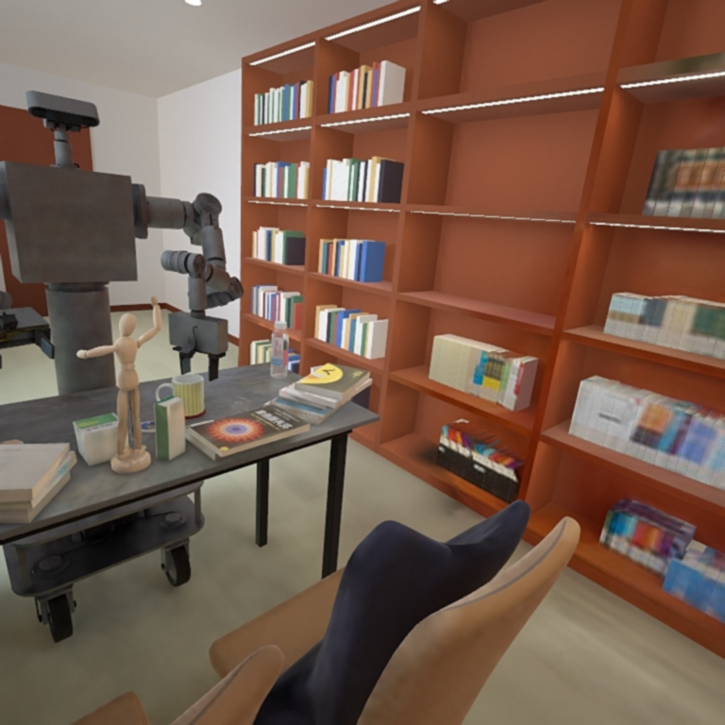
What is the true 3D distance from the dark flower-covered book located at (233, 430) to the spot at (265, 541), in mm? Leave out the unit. 962
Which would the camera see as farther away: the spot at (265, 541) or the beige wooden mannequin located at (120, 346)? spot at (265, 541)
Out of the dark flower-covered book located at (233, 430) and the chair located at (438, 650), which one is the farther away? dark flower-covered book
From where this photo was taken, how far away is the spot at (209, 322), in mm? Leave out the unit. 1120
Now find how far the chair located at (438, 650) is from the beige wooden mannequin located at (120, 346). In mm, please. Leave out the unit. 760
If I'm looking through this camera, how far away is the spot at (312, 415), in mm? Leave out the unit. 1234
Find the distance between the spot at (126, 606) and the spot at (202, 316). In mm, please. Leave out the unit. 1066
